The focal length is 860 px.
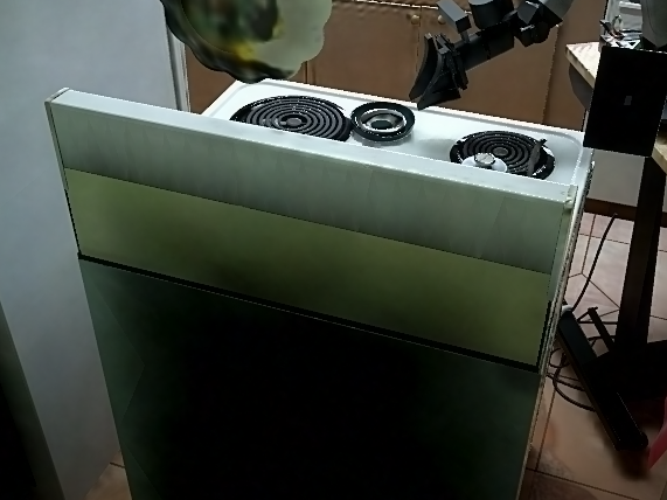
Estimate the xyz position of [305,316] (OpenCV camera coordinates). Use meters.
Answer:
(-0.042, 0.100, 1.292)

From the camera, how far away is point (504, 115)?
286.2 cm

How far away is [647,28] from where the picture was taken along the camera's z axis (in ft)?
5.368

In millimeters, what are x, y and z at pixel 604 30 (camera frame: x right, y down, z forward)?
(647, -523, 2035)

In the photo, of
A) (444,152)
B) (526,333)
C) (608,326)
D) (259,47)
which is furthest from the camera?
(608,326)

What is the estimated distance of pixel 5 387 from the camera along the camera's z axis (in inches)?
69.19

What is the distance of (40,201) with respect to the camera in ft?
5.365

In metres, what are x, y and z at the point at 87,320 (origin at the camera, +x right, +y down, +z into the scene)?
(-0.541, 0.155, 1.882)

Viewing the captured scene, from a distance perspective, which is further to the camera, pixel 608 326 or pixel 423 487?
pixel 608 326

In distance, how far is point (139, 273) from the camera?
1.373 metres

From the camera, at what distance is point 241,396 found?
145.8cm

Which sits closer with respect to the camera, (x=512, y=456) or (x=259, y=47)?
(x=259, y=47)

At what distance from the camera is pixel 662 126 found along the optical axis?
1.688 meters

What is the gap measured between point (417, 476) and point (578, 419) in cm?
97.4

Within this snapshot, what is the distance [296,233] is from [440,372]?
0.971 feet

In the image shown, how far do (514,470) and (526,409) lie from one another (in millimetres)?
137

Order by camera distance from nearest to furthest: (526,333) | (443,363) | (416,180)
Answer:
(416,180), (526,333), (443,363)

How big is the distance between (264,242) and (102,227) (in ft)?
0.943

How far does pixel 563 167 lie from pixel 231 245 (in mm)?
654

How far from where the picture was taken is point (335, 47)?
293.8 cm

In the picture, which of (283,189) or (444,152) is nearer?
(283,189)

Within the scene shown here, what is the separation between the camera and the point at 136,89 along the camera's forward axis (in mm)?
1865

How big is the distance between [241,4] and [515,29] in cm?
75.4
